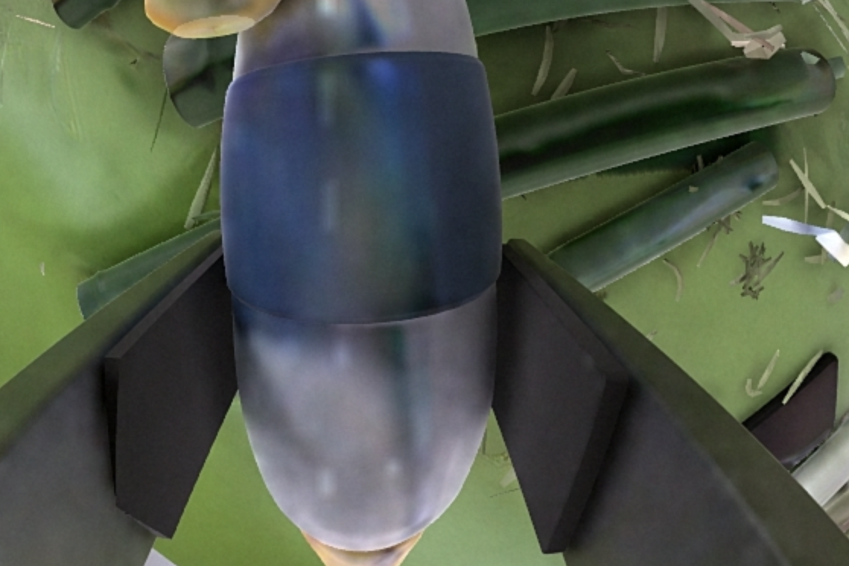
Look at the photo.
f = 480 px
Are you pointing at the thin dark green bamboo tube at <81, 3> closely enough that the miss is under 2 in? nope
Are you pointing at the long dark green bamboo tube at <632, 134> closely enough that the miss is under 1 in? nope
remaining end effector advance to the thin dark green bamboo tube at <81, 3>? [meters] ~0.050 m
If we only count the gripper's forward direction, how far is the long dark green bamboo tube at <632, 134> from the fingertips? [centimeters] ~4.8 cm
